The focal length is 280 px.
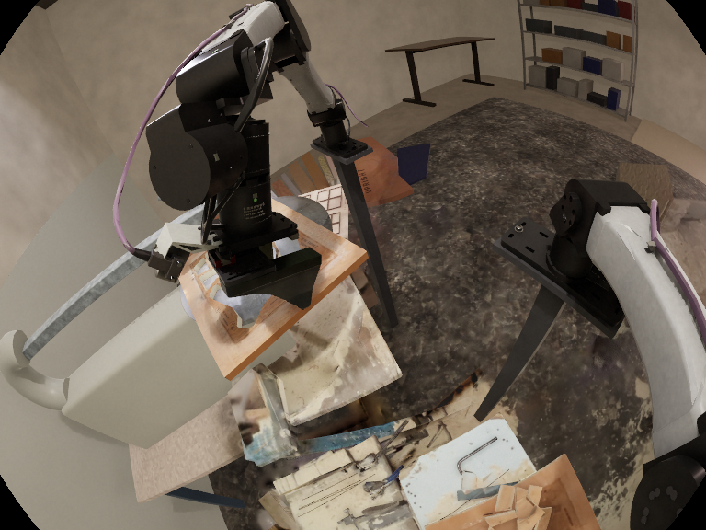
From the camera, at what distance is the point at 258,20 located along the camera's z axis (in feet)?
0.788

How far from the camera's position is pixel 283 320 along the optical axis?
35.2cm

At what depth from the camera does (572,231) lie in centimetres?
22.6

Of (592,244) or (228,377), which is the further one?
(228,377)

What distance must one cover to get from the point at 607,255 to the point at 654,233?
0.163 feet

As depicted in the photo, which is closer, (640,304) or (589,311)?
(640,304)

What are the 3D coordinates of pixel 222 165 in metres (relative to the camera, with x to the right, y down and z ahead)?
(-0.089, -0.067, 0.169)

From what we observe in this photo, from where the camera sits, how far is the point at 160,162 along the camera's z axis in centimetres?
15.5

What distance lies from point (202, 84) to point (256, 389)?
550 mm

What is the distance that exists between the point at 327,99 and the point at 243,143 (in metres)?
0.441

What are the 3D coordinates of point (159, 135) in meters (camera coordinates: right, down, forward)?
(-0.130, -0.086, 0.145)

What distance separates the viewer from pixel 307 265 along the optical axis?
0.898ft

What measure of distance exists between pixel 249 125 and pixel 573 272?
14.83 inches

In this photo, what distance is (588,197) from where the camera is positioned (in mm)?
183

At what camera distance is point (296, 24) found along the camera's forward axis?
31.3 centimetres

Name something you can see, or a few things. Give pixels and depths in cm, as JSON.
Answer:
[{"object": "wooden board", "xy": [563, 483], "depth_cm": 32.2}]

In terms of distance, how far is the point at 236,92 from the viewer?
0.200 m

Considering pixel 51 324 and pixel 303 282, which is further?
pixel 51 324
